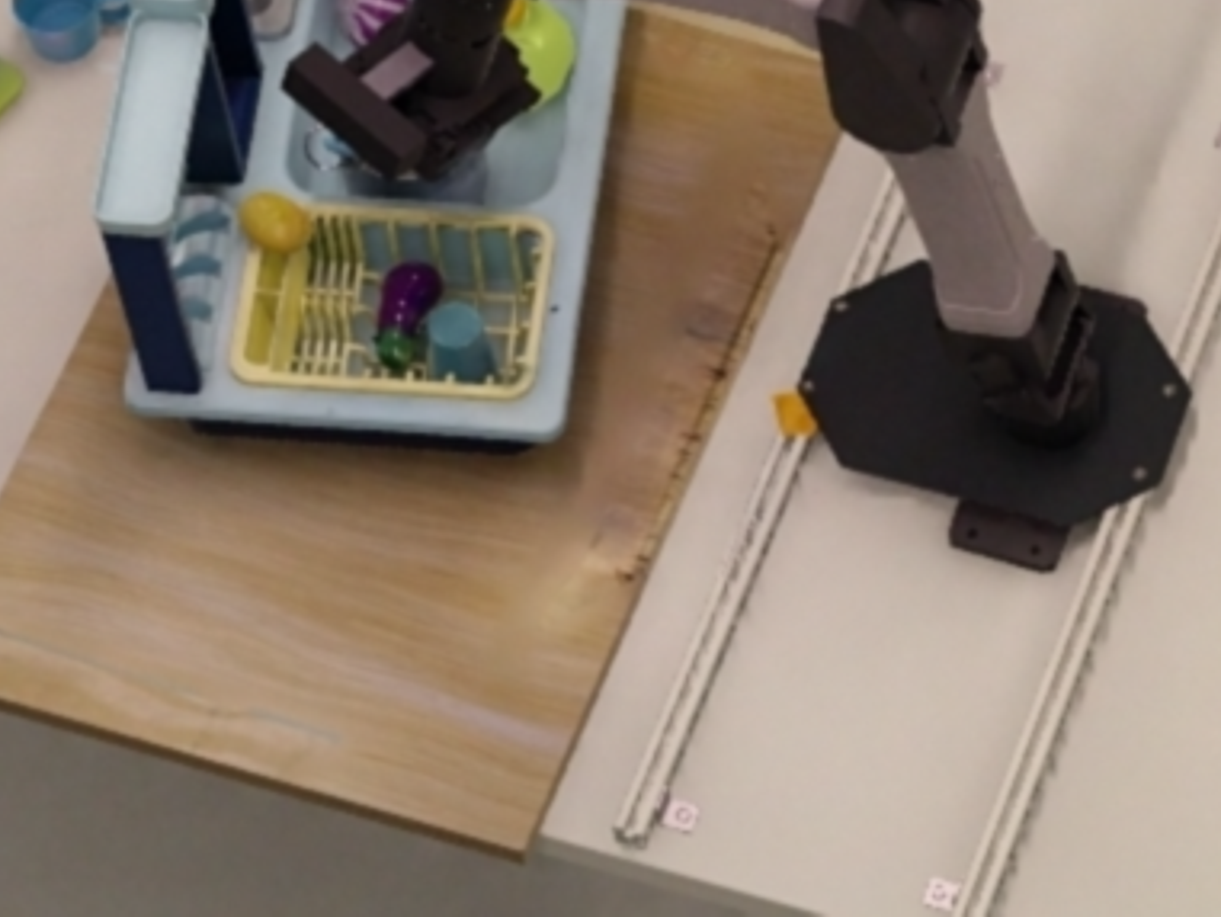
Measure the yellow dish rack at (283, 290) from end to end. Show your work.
True size: about 18.7 cm
Endpoints: (241, 291), (544, 310)
Size in pixels = sqrt((544 - 241)^2 + (310 - 291)^2) = 304 px
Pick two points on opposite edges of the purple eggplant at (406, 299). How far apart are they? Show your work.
True size: about 6.7 cm
Endpoints: (378, 356), (425, 263)
Size in pixels = sqrt((425 - 378)^2 + (356 - 263)^2) = 104 px
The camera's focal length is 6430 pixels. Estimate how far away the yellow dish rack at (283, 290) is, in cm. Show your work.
Distance from the camera = focal length * true size / size in pixels = 6430 * 18.7 / 304 = 395.5 cm
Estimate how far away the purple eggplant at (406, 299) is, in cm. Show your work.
Distance from the camera = focal length * true size / size in pixels = 6430 * 6.7 / 104 = 414.2 cm
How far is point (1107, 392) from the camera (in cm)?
393.3
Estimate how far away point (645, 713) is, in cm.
386.9
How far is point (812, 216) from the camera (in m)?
4.055
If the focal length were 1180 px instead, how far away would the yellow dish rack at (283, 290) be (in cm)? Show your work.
Distance from the camera = focal length * true size / size in pixels = 1180 * 18.7 / 304 = 72.6 cm
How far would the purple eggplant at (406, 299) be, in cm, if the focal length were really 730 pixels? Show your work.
Distance from the camera = focal length * true size / size in pixels = 730 * 6.7 / 104 = 47.0 cm
